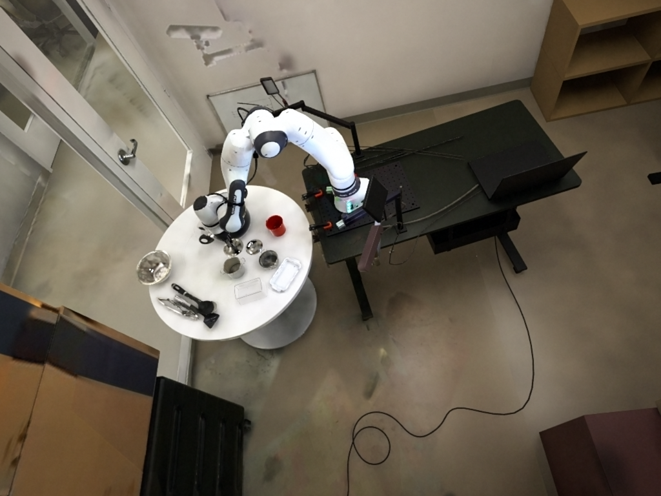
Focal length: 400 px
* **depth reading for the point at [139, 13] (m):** 2.50
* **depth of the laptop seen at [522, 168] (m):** 1.86
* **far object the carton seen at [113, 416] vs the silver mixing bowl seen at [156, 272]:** silver mixing bowl
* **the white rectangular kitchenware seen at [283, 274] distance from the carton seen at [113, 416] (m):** 0.91
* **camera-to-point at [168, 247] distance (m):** 2.24
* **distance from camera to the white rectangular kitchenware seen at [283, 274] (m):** 2.00
